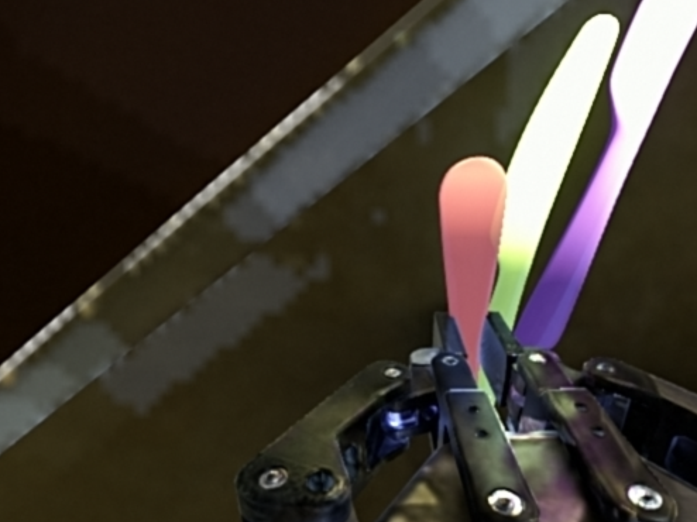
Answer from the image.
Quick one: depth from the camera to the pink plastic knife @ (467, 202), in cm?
13.8 cm, roughly.
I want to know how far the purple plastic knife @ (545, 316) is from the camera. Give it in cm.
I'd estimate 16.4 cm.
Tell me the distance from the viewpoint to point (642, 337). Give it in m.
Close to 0.182 m.
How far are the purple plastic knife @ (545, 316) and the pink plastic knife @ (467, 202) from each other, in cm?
Roughly 6.6 cm in a straight line.
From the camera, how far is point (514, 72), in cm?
The depth is 13.7 cm.
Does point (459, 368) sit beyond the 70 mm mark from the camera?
Yes.
